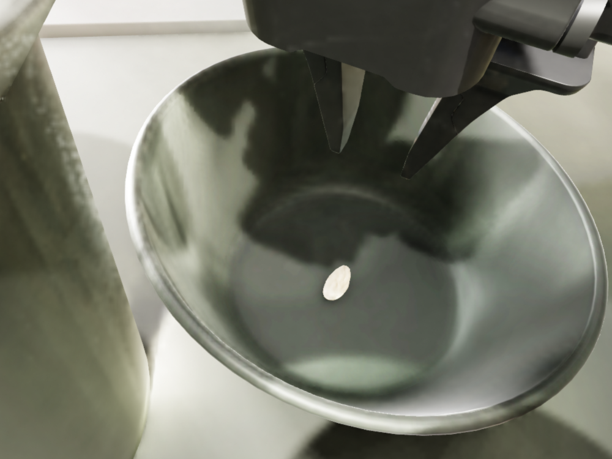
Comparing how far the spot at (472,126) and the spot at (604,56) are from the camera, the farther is the spot at (604,56).
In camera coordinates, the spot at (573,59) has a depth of 128 mm.
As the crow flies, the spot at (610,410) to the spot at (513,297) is 76 mm.
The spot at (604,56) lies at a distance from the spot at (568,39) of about 507 mm.
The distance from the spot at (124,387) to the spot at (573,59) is 178 mm.
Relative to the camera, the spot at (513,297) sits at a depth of 253 mm.
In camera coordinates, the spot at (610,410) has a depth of 254 mm.
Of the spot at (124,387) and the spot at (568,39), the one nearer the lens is the spot at (568,39).
